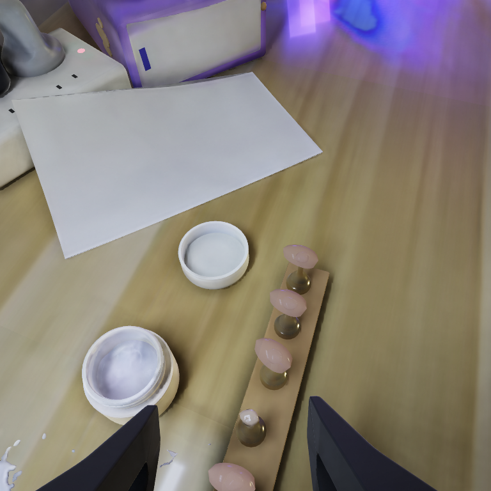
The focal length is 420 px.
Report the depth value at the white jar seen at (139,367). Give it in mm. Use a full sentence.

The white jar seen at (139,367) has a depth from the camera of 166 millimetres.

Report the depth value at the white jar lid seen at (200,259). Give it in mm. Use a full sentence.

The white jar lid seen at (200,259) has a depth from the camera of 203 millimetres.

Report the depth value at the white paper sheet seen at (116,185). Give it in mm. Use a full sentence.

The white paper sheet seen at (116,185) has a depth from the camera of 231 millimetres.

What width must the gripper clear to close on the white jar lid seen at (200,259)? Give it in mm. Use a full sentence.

The real-world width of the white jar lid seen at (200,259) is close to 33 millimetres.

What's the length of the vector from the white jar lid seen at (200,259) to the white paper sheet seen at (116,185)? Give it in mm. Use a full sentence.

The real-world distance between the white jar lid seen at (200,259) and the white paper sheet seen at (116,185) is approximately 69 millimetres.

